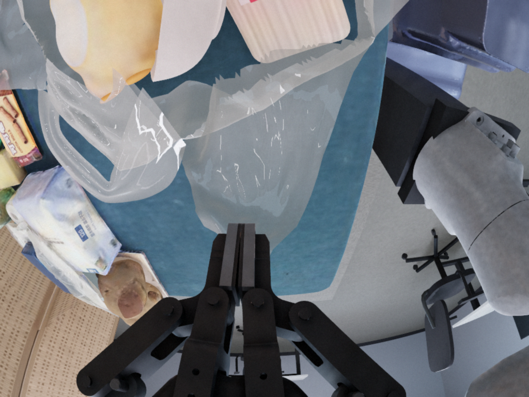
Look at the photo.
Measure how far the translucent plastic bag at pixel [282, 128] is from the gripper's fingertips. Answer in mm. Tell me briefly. I'd put it at 86 mm.
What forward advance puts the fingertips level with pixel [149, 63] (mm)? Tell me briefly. Around 109 mm to go.
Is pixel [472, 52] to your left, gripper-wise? no
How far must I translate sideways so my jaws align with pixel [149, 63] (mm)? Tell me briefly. 77 mm left or so.
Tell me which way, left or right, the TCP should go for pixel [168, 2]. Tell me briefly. My answer: left.
